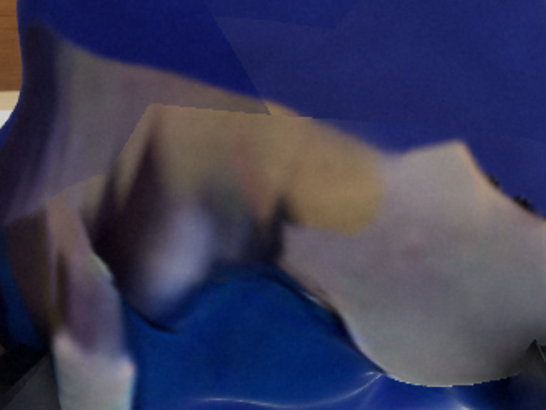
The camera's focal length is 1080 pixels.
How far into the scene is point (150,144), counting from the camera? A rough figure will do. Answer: 5 inches
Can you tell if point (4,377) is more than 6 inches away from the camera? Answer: no
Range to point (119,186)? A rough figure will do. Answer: 5 inches
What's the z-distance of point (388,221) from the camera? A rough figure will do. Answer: 4 inches
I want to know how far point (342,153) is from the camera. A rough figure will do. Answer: 5 inches
